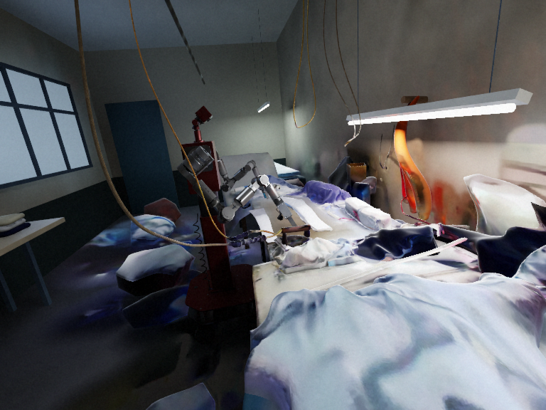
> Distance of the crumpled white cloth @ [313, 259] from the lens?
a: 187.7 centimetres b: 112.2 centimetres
b
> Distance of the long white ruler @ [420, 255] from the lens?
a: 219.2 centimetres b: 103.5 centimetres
b
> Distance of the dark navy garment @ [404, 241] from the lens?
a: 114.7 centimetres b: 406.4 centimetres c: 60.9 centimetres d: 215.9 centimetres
a
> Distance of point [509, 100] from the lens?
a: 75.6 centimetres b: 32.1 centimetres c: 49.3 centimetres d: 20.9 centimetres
a
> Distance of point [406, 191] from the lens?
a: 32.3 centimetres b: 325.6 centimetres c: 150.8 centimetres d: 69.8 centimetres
c
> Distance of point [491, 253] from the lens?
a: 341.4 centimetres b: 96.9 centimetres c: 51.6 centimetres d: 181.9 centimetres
b
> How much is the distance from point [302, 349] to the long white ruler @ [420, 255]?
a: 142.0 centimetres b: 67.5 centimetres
b
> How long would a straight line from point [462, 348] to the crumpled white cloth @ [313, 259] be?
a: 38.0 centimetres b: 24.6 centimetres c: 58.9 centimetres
c
